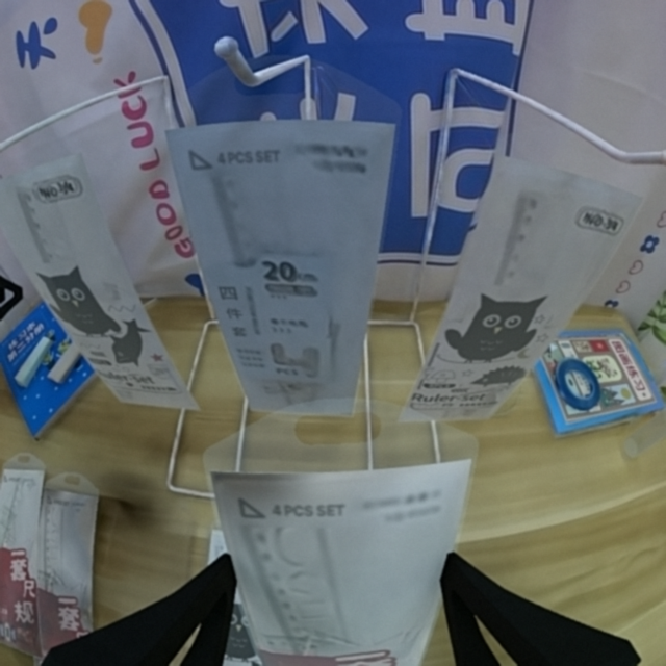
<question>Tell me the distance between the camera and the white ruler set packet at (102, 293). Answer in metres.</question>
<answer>Estimated at 0.16 m.</answer>
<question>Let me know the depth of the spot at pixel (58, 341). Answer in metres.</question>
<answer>Close to 0.36 m.</answer>
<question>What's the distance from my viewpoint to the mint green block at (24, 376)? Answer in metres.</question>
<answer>Roughly 0.32 m.</answer>
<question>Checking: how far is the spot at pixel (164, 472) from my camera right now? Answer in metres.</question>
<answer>0.28 m.</answer>
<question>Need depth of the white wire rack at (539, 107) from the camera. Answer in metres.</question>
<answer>That's 0.11 m.</answer>
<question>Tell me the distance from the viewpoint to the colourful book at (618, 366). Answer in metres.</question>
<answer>Estimated at 0.35 m.</answer>
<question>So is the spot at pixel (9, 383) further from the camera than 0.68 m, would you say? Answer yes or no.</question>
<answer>No.</answer>
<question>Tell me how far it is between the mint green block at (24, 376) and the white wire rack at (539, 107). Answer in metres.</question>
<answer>I get 0.55 m.</answer>
